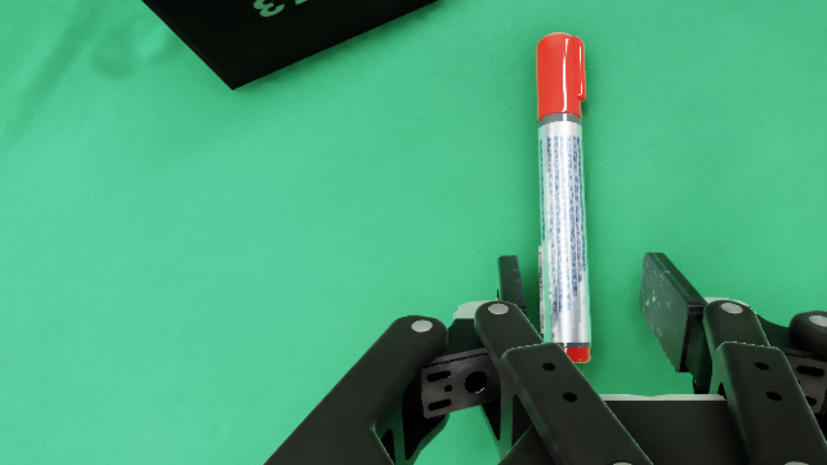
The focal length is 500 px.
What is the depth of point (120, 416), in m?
0.184
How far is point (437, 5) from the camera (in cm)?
22.0
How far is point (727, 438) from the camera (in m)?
0.086
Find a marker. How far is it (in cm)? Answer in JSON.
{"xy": [570, 275], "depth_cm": 18.1}
